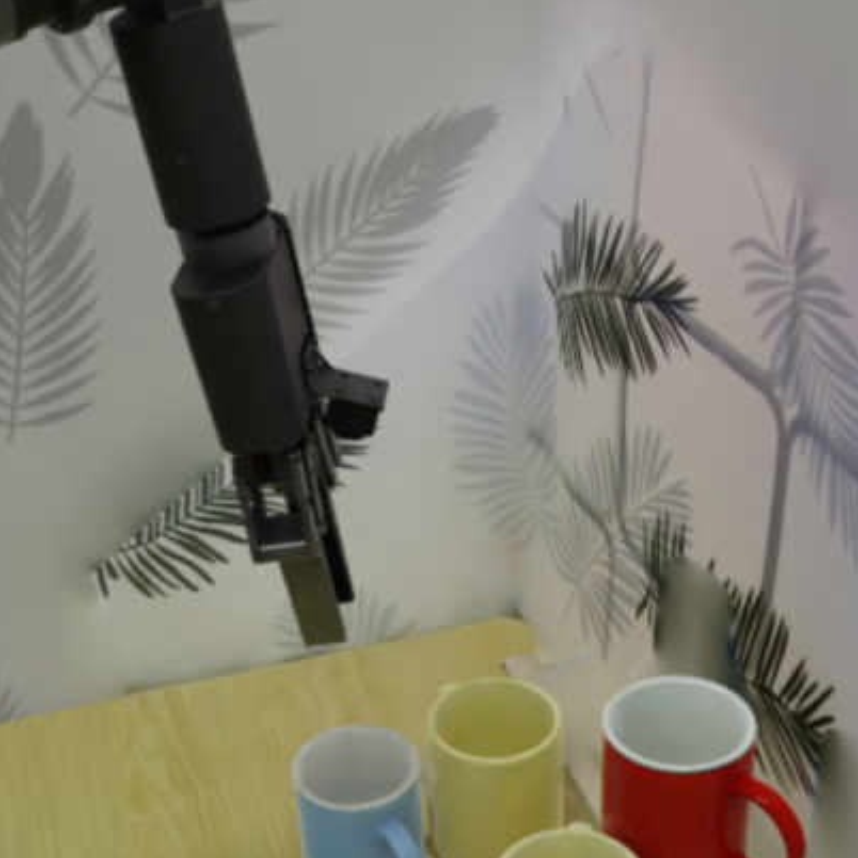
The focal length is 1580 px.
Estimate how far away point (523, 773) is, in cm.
90.3
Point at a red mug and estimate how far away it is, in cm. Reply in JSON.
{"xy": [660, 756], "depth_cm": 88.7}
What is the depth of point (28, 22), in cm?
60.4
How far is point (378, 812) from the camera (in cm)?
96.0
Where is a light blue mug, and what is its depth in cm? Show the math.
Position in the image: (366, 784)
Endpoints: (299, 826), (422, 810)
Span in pixels = √((422 - 299)² + (826 - 810)²) = 124 px
True span ≈ 7.8 cm
Depth = focal length · true span / span in pixels = 1580 · 7.8 / 124 = 99.4 cm
